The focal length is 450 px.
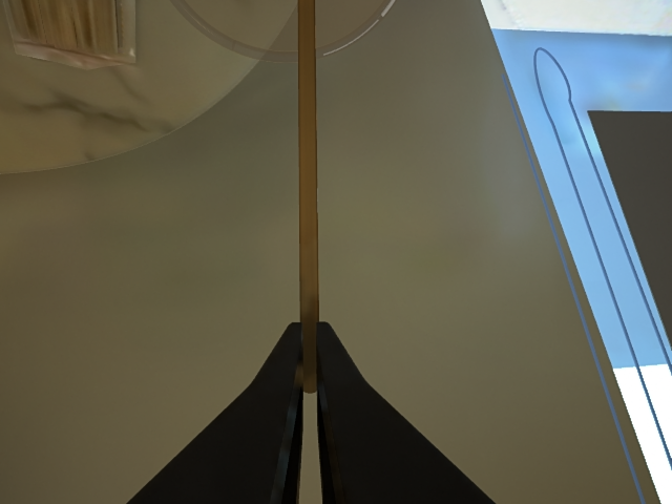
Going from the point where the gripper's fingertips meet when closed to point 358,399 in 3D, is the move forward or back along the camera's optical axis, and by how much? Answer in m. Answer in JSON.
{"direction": "back", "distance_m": 0.043}

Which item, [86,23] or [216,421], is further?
[86,23]

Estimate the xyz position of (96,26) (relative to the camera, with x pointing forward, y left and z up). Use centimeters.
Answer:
(35.7, 18.9, 17.7)

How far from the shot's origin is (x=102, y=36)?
1.201 ft

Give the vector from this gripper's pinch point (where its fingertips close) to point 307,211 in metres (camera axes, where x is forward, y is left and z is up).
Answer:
(0.006, 0.001, 0.034)

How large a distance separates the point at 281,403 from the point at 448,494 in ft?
0.098

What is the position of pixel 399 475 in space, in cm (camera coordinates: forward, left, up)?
(5.5, -0.8, -2.7)

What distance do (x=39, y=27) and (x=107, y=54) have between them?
0.170 ft

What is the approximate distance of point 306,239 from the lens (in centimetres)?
12.2

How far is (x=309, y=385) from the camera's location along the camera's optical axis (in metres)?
0.116

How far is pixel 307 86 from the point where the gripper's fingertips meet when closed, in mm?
70

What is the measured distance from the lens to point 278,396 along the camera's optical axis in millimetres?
75

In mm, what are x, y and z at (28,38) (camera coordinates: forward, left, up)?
(362, 245, 170)

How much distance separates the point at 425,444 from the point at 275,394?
2.6cm

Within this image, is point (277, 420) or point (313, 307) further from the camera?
point (313, 307)

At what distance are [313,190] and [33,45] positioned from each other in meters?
0.385

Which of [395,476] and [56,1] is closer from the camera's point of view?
[395,476]

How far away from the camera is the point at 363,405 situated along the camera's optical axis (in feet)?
0.236

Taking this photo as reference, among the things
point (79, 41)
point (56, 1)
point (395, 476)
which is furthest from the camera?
point (79, 41)

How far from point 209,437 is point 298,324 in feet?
0.156

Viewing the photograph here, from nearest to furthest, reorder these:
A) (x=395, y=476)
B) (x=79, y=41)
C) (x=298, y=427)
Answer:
(x=395, y=476), (x=298, y=427), (x=79, y=41)

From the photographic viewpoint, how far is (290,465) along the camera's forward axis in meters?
0.096

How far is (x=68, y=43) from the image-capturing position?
0.366m

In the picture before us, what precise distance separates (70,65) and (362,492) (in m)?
0.461

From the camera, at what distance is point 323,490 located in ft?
0.306

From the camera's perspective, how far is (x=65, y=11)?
0.342 meters

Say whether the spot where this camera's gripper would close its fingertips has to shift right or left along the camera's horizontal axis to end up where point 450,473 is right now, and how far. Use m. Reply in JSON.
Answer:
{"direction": "right", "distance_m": 0.021}
